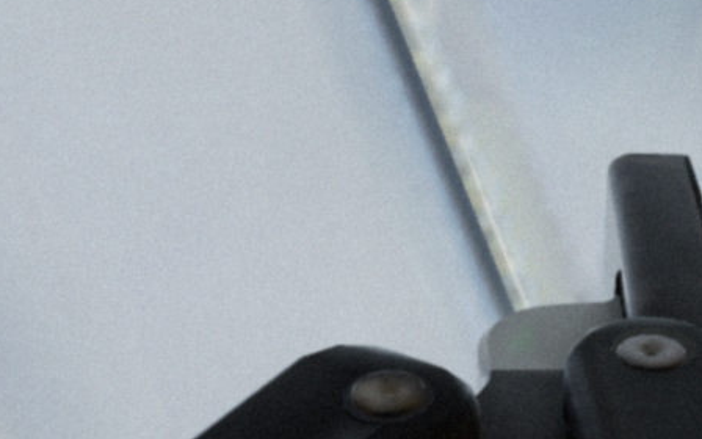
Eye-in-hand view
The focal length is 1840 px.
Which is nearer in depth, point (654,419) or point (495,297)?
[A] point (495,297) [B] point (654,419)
B
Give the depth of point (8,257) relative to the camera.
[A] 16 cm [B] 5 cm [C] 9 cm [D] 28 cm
D
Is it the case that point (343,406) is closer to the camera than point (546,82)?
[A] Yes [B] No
A
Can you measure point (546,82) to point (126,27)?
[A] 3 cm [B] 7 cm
B
